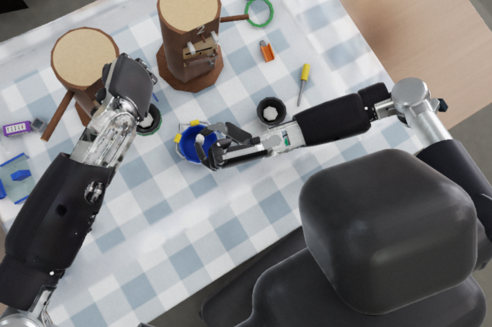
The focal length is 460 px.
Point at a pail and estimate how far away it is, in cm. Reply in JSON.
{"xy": [188, 150], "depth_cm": 98.7}
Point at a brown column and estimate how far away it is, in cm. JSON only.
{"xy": [191, 43], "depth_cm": 82.0}
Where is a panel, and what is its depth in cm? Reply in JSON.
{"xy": [15, 176], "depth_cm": 88.0}
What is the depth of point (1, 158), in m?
0.944
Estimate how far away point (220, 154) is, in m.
0.867
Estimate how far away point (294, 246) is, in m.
1.475
